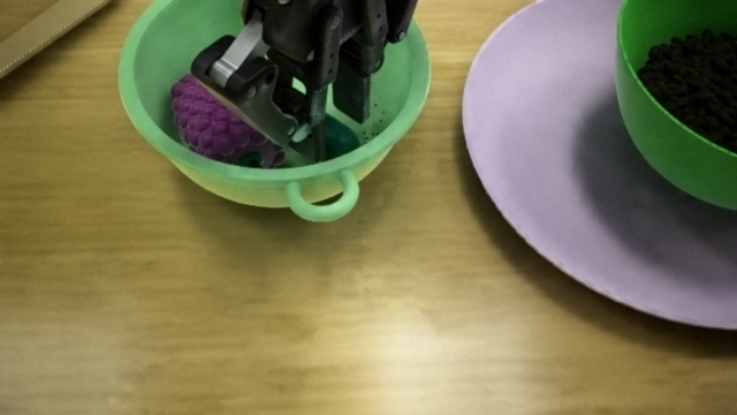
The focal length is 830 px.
Compute the depth of the surface at (x=51, y=69) in camera coordinates. Measure in m.
About 0.487 m
What's the camera depth reading for the surface at (x=153, y=70), in m?
About 0.443 m
Report the depth value at the surface at (x=329, y=318). Measure in m.
About 0.400 m
What distance separates the surface at (x=304, y=369) from the camera, in m?
About 0.384 m
Find the depth of the surface at (x=455, y=408). Measure in m.
About 0.377 m
Please give distance of the surface at (x=51, y=69) from the surface at (x=153, y=70). Measure in m.
About 0.084 m
Distance between the surface at (x=329, y=318) and the surface at (x=304, y=369) please
Measure in m.
About 0.029 m
I want to know how far the surface at (x=411, y=193) is from the surface at (x=455, y=408). Measure in m.
About 0.122 m
